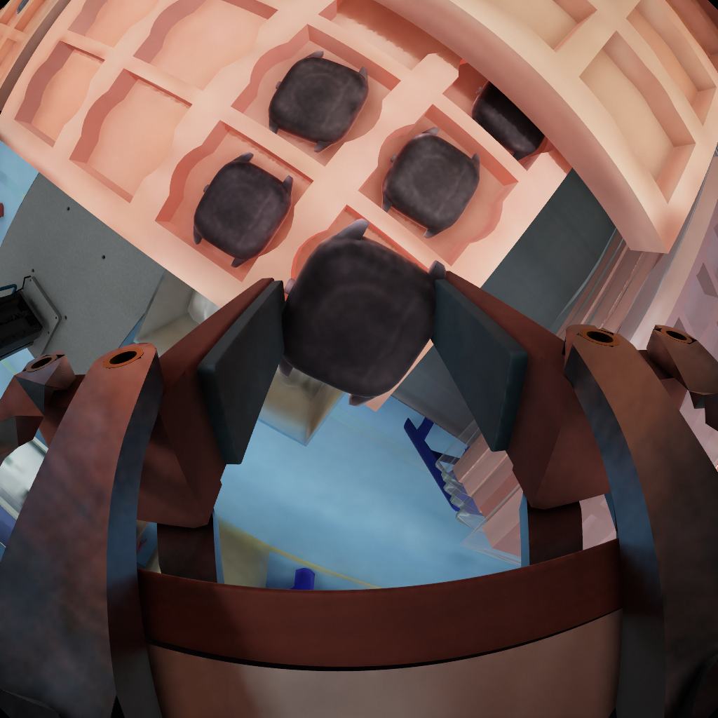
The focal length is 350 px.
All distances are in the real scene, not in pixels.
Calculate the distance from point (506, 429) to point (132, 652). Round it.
0.06 metres
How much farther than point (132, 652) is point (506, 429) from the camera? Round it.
0.04 metres
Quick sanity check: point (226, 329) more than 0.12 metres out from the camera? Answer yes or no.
No
